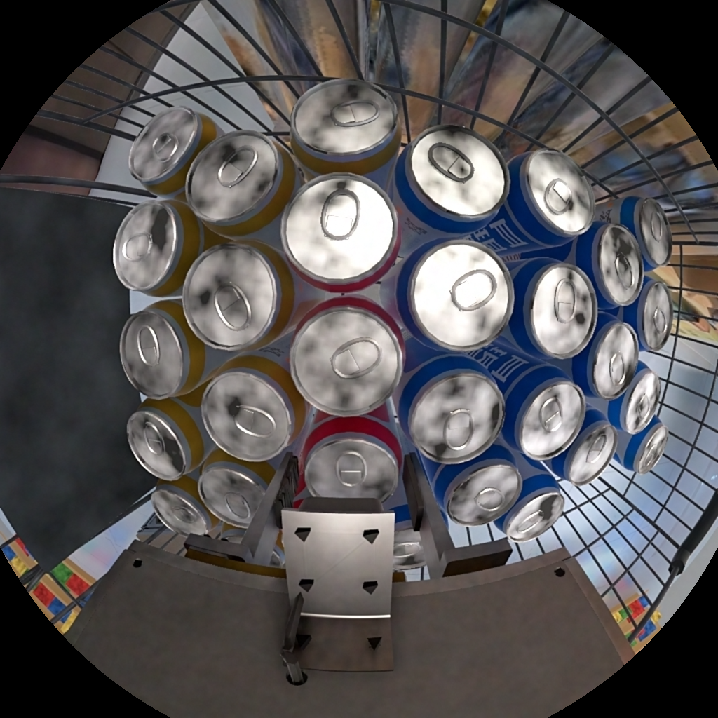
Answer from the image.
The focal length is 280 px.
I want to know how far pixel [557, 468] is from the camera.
Roughly 166 mm
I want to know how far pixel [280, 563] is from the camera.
Roughly 177 mm
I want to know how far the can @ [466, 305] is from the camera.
Roughly 128 mm
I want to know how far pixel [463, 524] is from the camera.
Roughly 160 mm
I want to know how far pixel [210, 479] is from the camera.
Roughly 157 mm
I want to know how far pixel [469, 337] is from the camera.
Roughly 133 mm
